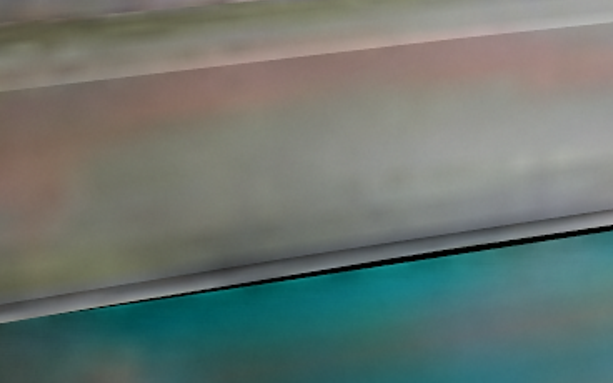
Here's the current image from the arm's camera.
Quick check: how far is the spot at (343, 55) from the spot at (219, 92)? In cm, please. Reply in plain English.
The 3D distance between the spot at (343, 55) and the spot at (219, 92) comes to 0.4 cm.
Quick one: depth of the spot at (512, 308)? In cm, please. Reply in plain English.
Seen from the camera, the spot at (512, 308) lies at a depth of 3.5 cm.
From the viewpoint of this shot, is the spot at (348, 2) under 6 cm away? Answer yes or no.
Yes
